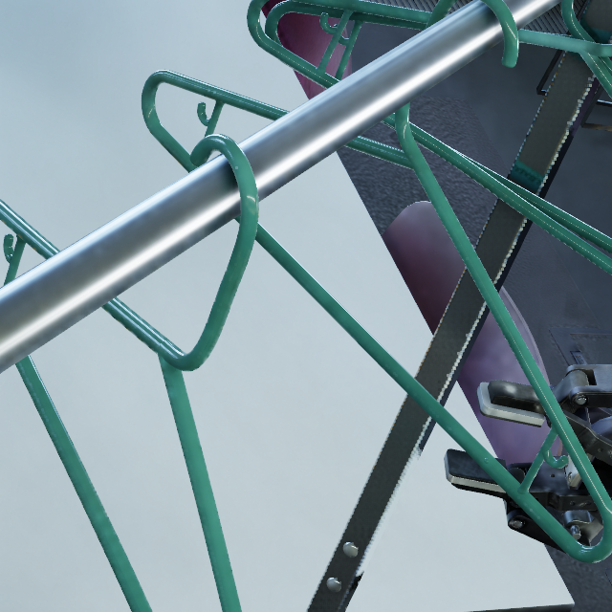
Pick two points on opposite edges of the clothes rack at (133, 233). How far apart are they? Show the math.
Physical size: about 2.5 cm
Edge pixels: (91, 232), (128, 288)
Size in the image = sqrt((128 - 91)^2 + (288 - 232)^2) = 67 px
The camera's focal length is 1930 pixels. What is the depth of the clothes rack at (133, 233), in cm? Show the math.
Distance from the camera = focal length * physical size / size in the image = 1930 * 2.5 / 67 = 72.0 cm
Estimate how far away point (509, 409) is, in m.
1.056
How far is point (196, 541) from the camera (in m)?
1.841
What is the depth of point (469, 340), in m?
1.368
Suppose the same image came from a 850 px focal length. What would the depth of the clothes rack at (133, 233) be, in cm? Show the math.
Distance from the camera = focal length * physical size / size in the image = 850 * 2.5 / 67 = 31.7 cm
